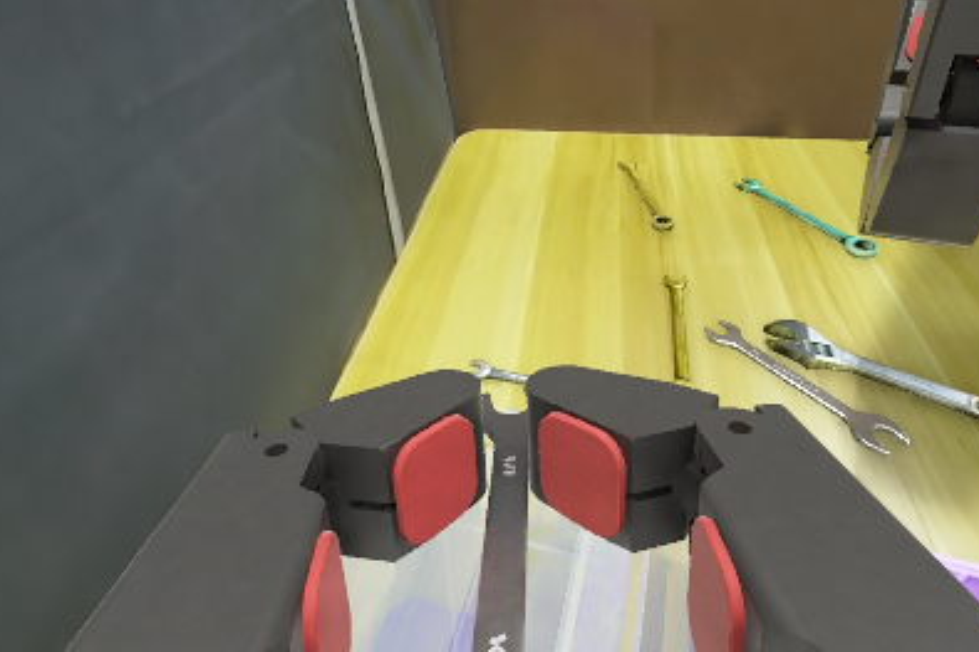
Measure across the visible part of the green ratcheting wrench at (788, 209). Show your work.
Real size ~ 16.6 cm
Opposite edges: (738, 183), (874, 255)
Size in the image = sqrt((874 - 738)**2 + (255 - 183)**2) = 154 px
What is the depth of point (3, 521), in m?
0.197
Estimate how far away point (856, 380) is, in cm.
42.9
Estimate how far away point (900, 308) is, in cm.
48.9
